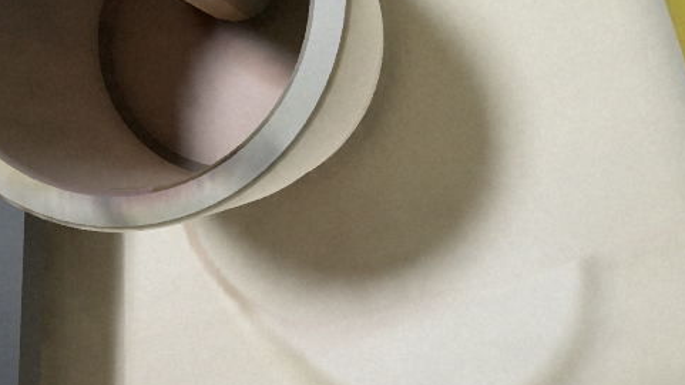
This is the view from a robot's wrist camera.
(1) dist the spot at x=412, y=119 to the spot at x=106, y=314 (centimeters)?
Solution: 10.7 centimeters
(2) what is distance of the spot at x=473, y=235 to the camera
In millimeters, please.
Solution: 306 millimeters
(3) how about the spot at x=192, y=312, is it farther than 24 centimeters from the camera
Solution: Yes
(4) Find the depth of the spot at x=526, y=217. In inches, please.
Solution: 12.0 inches
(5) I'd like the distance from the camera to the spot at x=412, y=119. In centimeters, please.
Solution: 30.7 centimeters
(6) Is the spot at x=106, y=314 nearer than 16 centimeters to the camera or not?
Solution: No
